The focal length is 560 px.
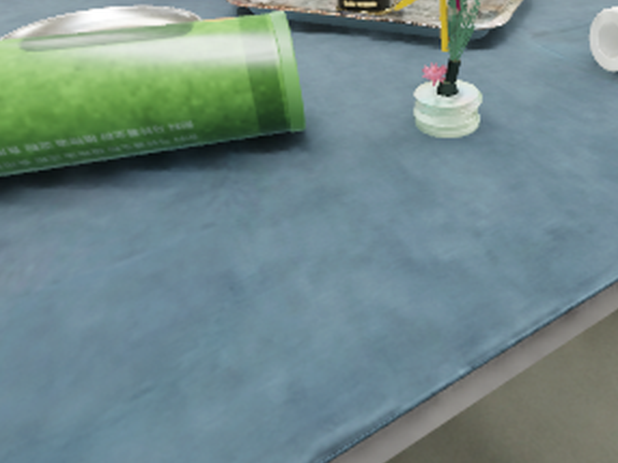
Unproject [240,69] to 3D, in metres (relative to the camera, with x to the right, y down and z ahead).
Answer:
(-0.030, -0.081, 0.287)

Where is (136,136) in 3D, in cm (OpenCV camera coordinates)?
(-7.8, -4.8, 30.1)

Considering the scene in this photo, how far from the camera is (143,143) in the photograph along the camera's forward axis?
306 millimetres

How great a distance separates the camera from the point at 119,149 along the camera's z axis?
1.012 ft

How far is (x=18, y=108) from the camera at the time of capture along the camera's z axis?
0.287 meters

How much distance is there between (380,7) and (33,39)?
11.05 inches

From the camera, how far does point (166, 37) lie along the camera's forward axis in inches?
11.47

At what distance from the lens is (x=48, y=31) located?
1.643ft

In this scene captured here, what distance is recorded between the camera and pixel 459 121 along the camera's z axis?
30.3 centimetres

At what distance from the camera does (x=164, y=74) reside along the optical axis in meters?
0.287

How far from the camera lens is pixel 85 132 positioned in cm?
29.5
